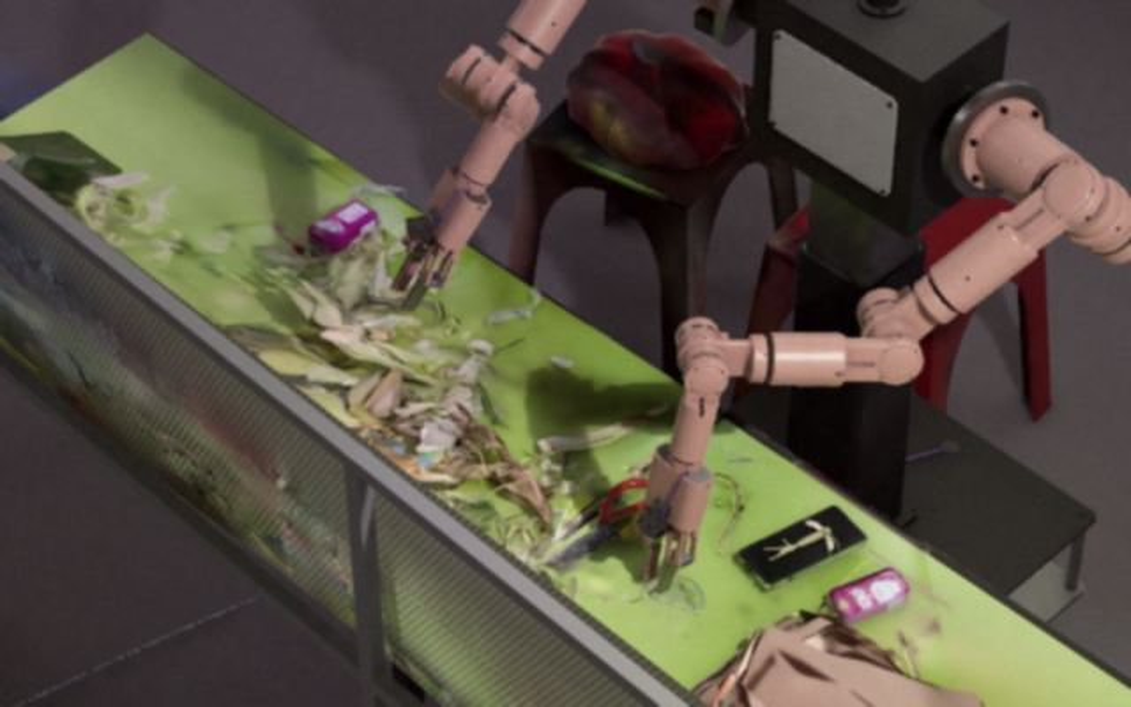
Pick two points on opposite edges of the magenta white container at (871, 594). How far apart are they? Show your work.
Actual span ≈ 11.8 cm
Edges: (820, 614), (904, 582)
Apparent span = √((904 − 820)² + (614 − 582)²) = 90 px
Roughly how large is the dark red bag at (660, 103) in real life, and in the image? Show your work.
Actual span ≈ 28.2 cm
Edges: (595, 45), (718, 155)
Apparent span = √((718 − 595)² + (155 − 45)²) = 165 px
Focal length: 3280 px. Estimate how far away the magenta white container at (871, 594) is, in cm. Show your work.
Depth = focal length × actual span / apparent span = 3280 × 11.8 / 90 = 430.0 cm
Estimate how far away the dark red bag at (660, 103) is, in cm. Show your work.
Depth = focal length × actual span / apparent span = 3280 × 28.2 / 165 = 560.6 cm
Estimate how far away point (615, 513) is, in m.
4.395
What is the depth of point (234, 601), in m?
5.412
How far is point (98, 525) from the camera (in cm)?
553.4
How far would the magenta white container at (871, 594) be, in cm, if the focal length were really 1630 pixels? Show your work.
Depth = focal length × actual span / apparent span = 1630 × 11.8 / 90 = 213.7 cm
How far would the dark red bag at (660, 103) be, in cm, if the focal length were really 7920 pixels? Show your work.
Depth = focal length × actual span / apparent span = 7920 × 28.2 / 165 = 1353.6 cm
